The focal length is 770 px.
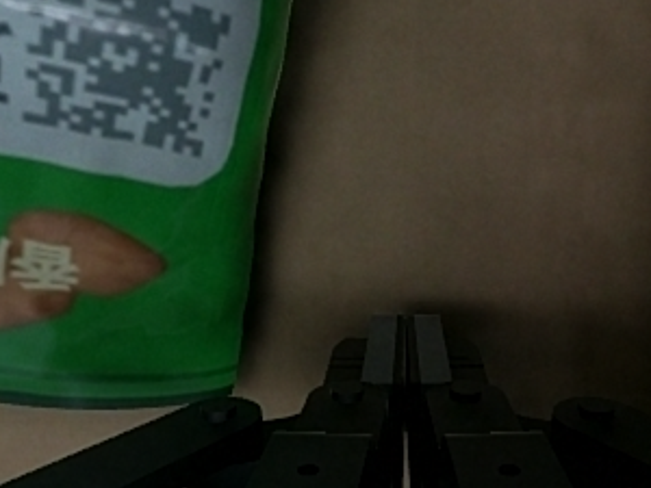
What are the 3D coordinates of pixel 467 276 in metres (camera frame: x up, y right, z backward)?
(-0.007, 0.031, -0.164)

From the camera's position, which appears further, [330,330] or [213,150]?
[330,330]

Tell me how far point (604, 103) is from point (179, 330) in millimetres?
96

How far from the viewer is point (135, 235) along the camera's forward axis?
141 mm

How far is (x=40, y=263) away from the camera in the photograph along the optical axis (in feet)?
0.472

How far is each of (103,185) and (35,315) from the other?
0.105 feet

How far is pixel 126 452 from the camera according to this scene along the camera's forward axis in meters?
0.100

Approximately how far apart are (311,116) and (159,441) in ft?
0.261

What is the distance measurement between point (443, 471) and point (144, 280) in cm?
7.7

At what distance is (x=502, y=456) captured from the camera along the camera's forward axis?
0.084 m

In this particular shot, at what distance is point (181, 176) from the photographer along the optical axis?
0.137 m

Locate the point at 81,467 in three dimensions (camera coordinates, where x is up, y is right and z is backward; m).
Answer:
(-0.028, -0.030, -0.096)

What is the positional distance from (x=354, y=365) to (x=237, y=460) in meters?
0.038

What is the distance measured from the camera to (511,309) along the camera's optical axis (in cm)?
16.5

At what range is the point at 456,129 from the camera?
0.520 ft

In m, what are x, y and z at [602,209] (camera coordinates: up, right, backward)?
(0.007, 0.058, -0.159)

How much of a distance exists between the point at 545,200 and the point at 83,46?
0.091m

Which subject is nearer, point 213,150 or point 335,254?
point 213,150

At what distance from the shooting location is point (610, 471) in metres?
0.095

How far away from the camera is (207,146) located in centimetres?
13.5
